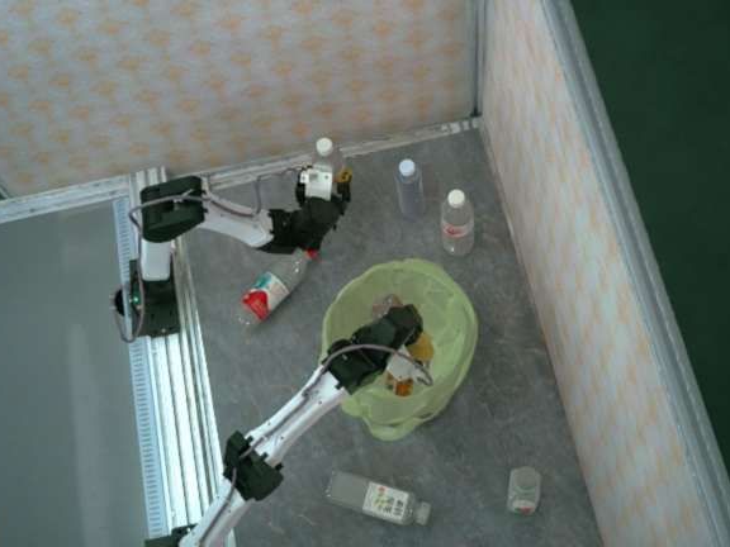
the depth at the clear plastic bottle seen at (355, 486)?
199 cm
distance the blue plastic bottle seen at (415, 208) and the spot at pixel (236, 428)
60 cm
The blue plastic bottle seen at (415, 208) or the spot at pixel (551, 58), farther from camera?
the blue plastic bottle seen at (415, 208)
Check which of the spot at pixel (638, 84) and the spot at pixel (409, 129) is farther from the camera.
the spot at pixel (638, 84)
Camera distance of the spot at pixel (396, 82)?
224 cm
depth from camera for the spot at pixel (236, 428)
212 cm
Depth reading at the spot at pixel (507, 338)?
213 cm
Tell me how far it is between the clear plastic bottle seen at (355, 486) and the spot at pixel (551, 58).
93 cm
